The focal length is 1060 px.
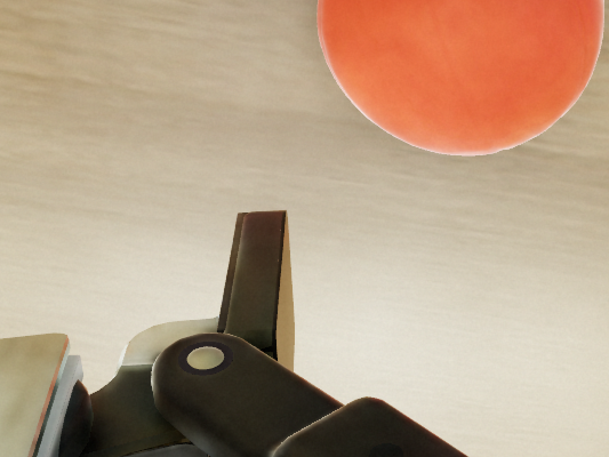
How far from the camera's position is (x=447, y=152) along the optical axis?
20.0cm

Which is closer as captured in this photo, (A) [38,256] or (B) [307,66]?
(B) [307,66]

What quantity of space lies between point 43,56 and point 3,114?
0.73 inches

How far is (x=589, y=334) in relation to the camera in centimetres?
28.5

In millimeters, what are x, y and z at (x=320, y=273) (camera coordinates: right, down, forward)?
(4, 12, 272)

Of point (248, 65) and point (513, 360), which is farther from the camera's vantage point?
point (513, 360)

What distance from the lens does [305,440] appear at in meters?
0.095

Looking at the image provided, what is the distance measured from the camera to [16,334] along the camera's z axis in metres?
0.284

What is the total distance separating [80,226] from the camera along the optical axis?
0.860 feet

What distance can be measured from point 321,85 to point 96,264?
0.077 m

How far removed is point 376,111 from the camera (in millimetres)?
193

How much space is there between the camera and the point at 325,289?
27.5 centimetres

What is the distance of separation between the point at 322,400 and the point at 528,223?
0.165m

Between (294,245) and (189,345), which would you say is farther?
(294,245)

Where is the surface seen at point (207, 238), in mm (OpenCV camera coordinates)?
(-24, 2, 264)

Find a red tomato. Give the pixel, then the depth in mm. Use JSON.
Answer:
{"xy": [424, 41], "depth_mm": 179}

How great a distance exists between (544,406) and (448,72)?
0.151 metres

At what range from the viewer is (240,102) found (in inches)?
9.48
